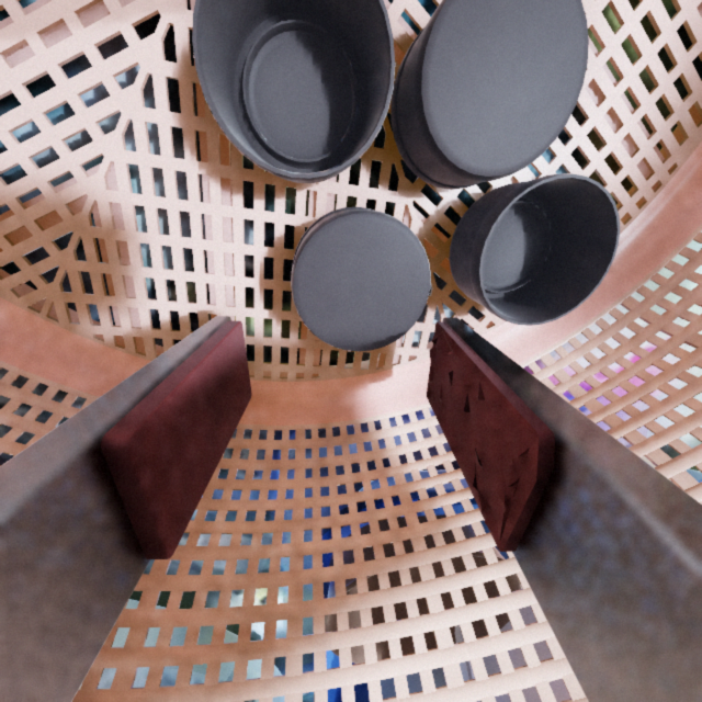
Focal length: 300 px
Input: Depth reading at the surface at (x=563, y=647)? Measure in cm. Round it. Just the number.
Output: 3
Input: Estimate the true distance between the surface at (x=100, y=27) and the pink colander @ (x=30, y=332). Measure in cm. Round it. Just the number.
Output: 7
Input: Distance from camera to the surface at (x=249, y=462) minus distance to the black cap @ (x=372, y=252): what is it? Measure in cm. Round it. Just the number.
Output: 3
